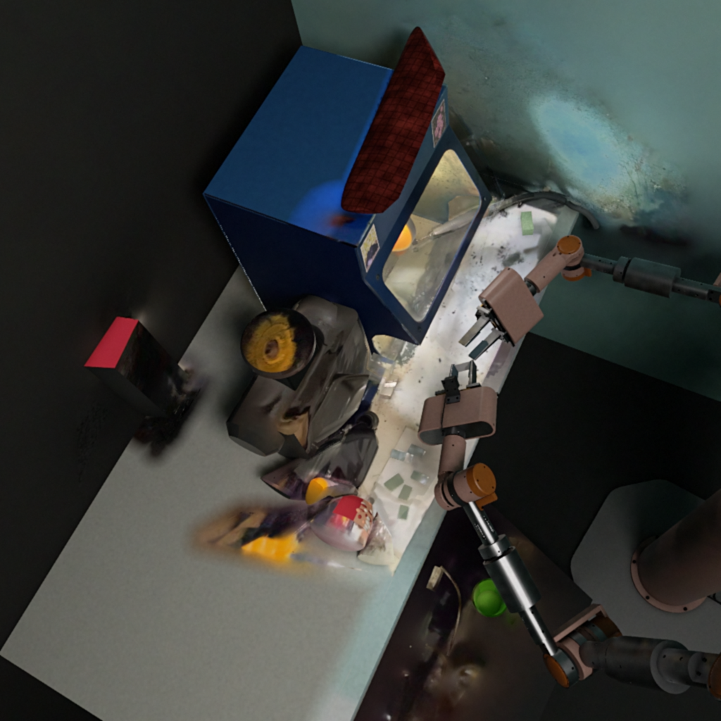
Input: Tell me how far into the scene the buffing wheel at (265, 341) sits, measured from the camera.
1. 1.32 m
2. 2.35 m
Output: 1
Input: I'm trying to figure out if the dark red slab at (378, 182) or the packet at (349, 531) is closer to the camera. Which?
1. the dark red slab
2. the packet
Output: 1
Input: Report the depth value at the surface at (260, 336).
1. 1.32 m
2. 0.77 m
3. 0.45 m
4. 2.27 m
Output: 1
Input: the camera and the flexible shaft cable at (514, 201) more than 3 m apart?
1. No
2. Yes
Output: 1
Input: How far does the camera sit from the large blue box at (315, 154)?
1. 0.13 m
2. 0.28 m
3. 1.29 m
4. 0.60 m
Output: 3
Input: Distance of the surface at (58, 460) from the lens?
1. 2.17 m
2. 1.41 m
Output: 2
